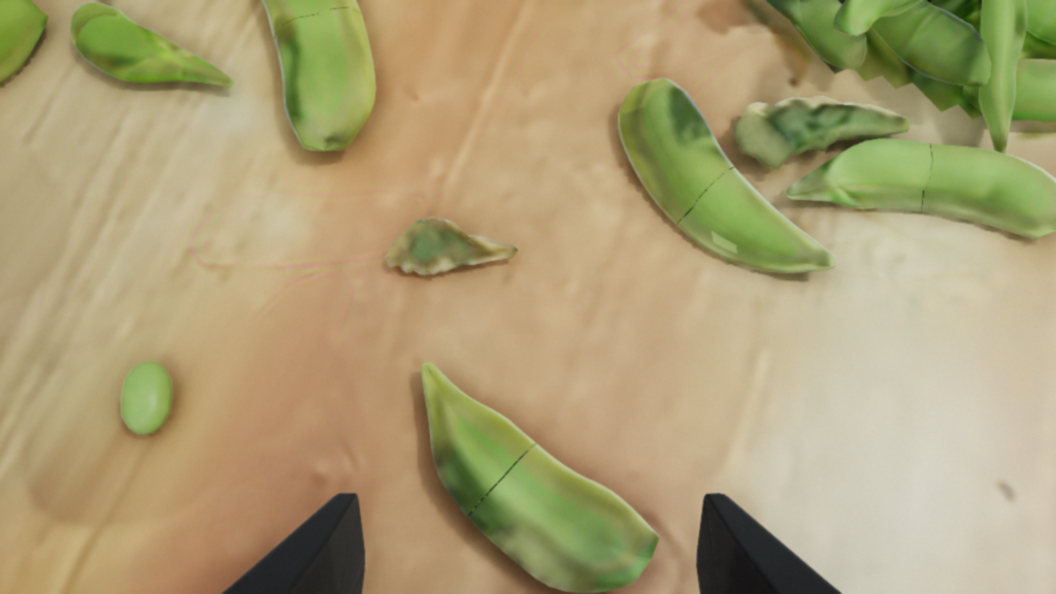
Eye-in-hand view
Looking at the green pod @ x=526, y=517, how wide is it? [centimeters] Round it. About 2 cm, judging by the image.
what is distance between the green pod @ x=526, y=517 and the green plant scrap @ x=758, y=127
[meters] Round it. roughly 0.10 m
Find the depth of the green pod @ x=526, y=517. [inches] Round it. It's roughly 6 in from the lens.
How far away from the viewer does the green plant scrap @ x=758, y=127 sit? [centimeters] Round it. Roughly 18 cm.
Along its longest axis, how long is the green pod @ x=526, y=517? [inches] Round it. That's around 1 in.
